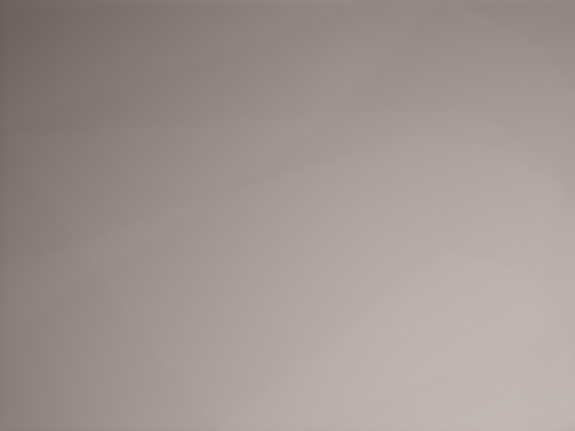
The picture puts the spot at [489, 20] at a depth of 194 centimetres.
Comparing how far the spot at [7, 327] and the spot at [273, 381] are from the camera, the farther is the spot at [273, 381].
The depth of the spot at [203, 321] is 192 centimetres.
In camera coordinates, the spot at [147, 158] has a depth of 170 centimetres.
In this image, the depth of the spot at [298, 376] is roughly 212 centimetres.
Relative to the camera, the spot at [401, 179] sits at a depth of 201 centimetres.
